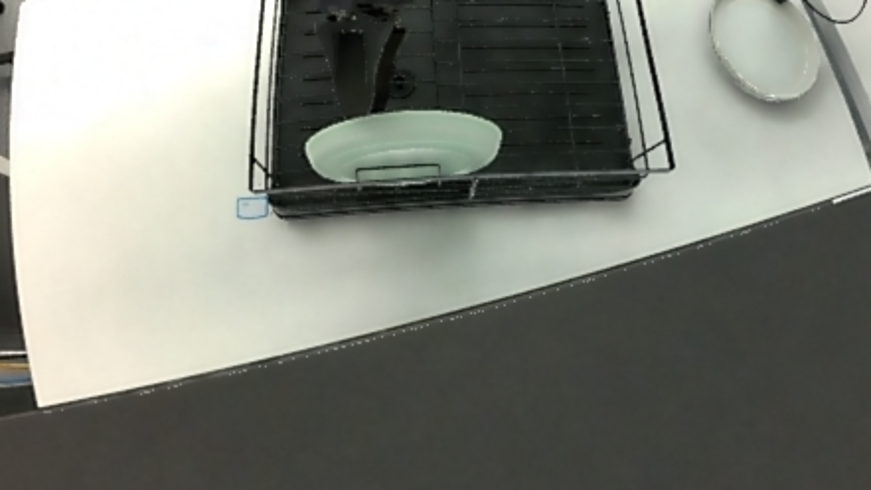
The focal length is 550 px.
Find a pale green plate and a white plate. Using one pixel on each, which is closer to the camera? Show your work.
Pale green plate: at (354, 147), depth ≈ 42.9 cm
White plate: at (773, 36), depth ≈ 69.3 cm
Depths: 42.9 < 69.3
Closer: pale green plate
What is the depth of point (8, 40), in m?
1.281
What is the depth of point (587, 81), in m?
0.616
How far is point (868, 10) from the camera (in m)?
0.753
